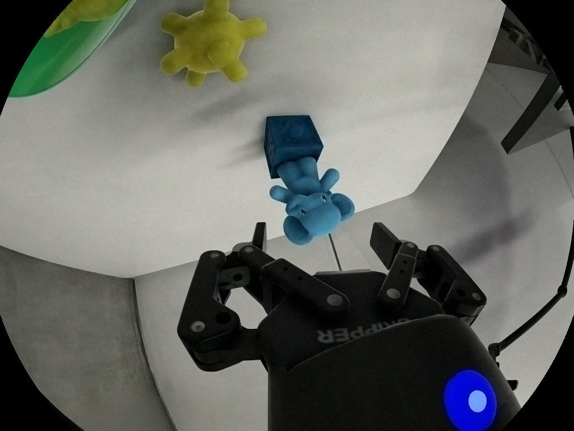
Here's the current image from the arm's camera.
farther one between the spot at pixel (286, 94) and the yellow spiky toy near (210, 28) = the spot at pixel (286, 94)
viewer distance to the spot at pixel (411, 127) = 28.9 centimetres
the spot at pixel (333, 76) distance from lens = 18.6 centimetres
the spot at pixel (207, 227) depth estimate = 46.0 centimetres
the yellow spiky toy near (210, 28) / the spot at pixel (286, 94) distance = 12.6 centimetres
